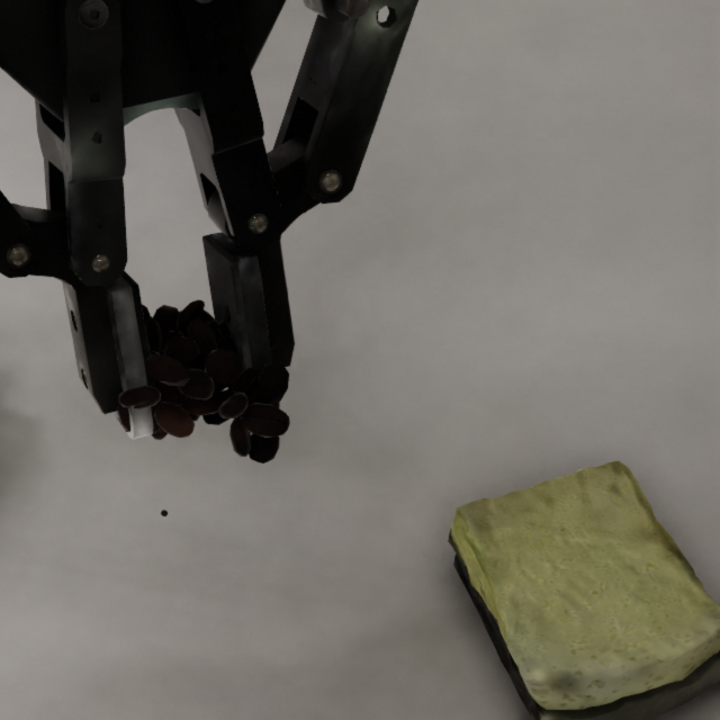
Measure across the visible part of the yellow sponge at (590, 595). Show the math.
Physical span ≈ 5.1 cm
Endpoints: (493, 643), (680, 551)
Span in pixels = sqrt((680 - 493)^2 + (643 - 551)^2) = 208 px
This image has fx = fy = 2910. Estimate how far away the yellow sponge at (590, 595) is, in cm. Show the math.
Distance from the camera = focal length * physical span / span in pixels = 2910 * 5.1 / 208 = 71.4 cm
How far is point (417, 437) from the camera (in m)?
0.767
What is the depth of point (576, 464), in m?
0.759
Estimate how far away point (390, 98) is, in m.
0.866
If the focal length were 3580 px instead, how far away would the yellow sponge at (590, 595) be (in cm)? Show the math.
Distance from the camera = focal length * physical span / span in pixels = 3580 * 5.1 / 208 = 87.8 cm
